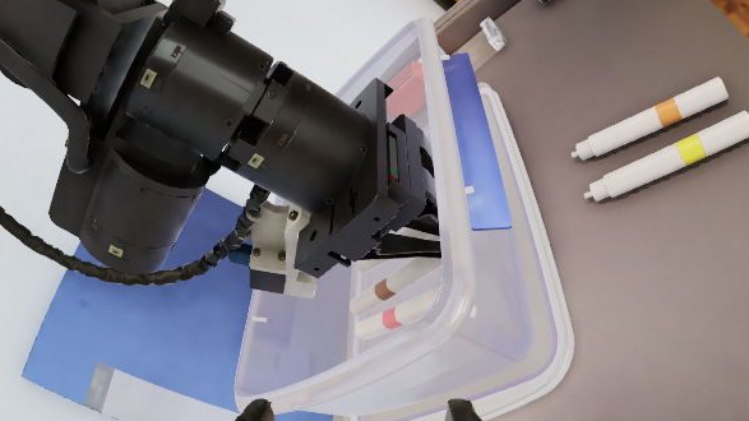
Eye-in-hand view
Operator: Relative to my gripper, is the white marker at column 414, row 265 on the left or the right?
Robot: Relative to the end effector, the white marker at column 414, row 265 falls on the right.
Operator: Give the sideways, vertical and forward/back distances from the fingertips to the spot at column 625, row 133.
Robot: To land the fingertips on the spot at column 625, row 133, translate the gripper 5.7 inches right, 1.3 inches up and 5.6 inches forward.
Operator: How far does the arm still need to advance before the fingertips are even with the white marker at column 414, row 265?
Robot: The along-axis distance from the fingertips to the white marker at column 414, row 265 works out to 6.7 inches.
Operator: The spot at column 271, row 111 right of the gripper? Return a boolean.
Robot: False
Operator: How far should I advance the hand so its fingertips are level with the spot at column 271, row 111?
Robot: Only counting the approach direction, the spot at column 271, row 111 is forward of the fingertip plane by 4.4 inches.
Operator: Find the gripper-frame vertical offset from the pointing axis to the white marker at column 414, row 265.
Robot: In gripper coordinates, the vertical correction needed to align with the white marker at column 414, row 265 is 2.7 inches down.
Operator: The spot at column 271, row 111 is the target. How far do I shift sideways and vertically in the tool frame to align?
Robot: The alignment correction needed for the spot at column 271, row 111 in the end effector's frame is 1.5 inches left and 1.8 inches up.
